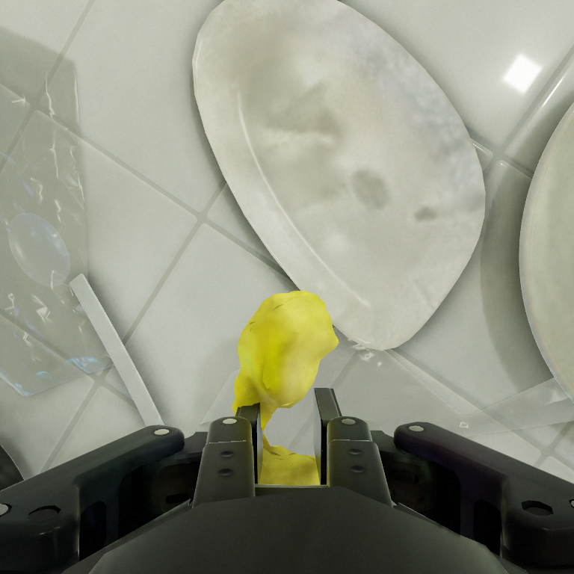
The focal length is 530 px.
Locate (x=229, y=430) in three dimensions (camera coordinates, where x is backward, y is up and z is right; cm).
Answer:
(-14.5, -3.9, -1.6)

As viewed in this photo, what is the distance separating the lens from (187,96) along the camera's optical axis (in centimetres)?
28.1

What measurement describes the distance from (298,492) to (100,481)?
2.98 inches

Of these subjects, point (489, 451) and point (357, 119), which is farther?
point (357, 119)

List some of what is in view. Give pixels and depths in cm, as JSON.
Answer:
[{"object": "white utensil", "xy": [82, 296], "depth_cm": 28.8}, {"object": "oval dish", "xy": [379, 144], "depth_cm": 27.1}]

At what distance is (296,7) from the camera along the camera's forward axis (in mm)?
259

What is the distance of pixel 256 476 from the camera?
160mm

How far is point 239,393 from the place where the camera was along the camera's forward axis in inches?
6.84

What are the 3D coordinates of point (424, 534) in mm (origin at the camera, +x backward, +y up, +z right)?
(-61, -29, 16)

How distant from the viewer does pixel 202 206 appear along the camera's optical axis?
287 mm

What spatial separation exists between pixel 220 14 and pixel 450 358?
210 millimetres

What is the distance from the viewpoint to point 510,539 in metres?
0.10

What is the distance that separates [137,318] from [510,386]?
0.21 m

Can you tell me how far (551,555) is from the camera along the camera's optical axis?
9.9 centimetres

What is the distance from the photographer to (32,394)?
31.0cm

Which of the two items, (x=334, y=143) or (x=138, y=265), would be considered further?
(x=138, y=265)
